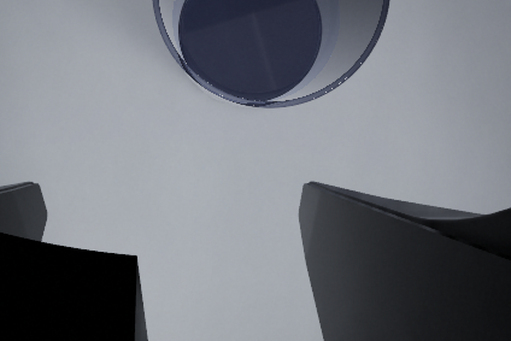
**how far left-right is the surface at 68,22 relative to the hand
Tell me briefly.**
Just about 5.7 cm to the left.

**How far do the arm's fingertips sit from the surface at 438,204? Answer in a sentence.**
The gap is 18.8 cm.

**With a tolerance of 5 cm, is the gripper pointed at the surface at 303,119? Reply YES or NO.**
NO

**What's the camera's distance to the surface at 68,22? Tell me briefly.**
Roughly 27.3 cm.

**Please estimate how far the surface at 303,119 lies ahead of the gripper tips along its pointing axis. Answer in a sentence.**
The surface at 303,119 is 12.0 cm ahead.

